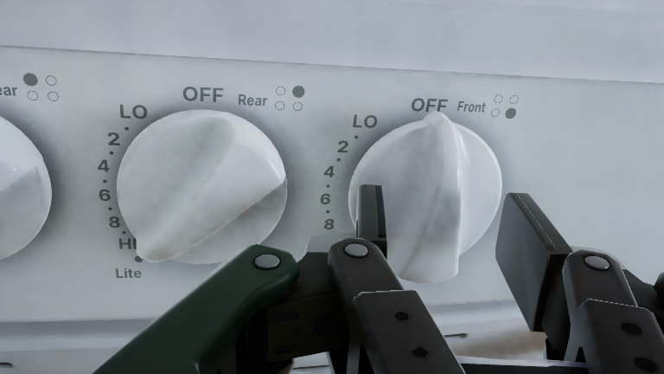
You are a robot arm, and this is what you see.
point column 178, row 265 depth ... 199 millimetres
distance between point column 178, row 265 and point column 397, row 332 ... 125 millimetres
true distance point column 347, row 132 to point column 529, row 288 ... 75 millimetres
depth of point column 45, row 364 ... 242 millimetres
point column 238, row 226 compared to point column 529, row 288, nearer ... point column 529, row 288
distance from camera to point column 622, row 283 ... 115 millimetres
farther from viewpoint point column 347, row 132 vs point column 397, row 332 ... point column 347, row 132
point column 45, row 364–point column 238, row 226 distance ... 126 millimetres
